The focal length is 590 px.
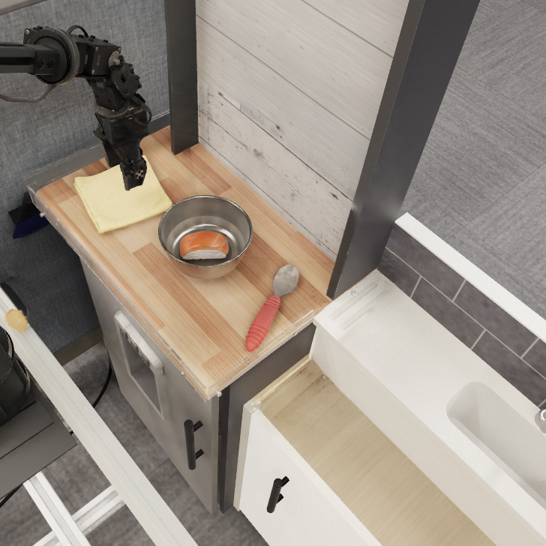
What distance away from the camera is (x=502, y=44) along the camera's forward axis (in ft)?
7.26

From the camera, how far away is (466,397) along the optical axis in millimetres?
721

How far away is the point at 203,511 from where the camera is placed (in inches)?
45.29

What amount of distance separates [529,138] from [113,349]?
1.51 metres

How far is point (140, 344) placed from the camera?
0.81m

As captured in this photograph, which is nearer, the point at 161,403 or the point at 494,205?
the point at 161,403

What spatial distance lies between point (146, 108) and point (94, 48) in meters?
0.10

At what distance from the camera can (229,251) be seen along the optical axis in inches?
30.31

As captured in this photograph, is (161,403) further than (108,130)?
Yes

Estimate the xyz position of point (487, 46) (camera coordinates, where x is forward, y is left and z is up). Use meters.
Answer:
(2.195, -0.796, 0.841)

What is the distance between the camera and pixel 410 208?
167.5 centimetres

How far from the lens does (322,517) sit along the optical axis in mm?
762

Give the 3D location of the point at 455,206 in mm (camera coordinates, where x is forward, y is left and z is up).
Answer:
(1693, -523, 190)

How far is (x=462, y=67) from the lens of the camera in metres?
2.10

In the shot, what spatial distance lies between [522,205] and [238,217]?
1.23 metres

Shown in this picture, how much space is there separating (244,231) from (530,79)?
175.2 cm

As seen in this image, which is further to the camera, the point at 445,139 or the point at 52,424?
the point at 445,139
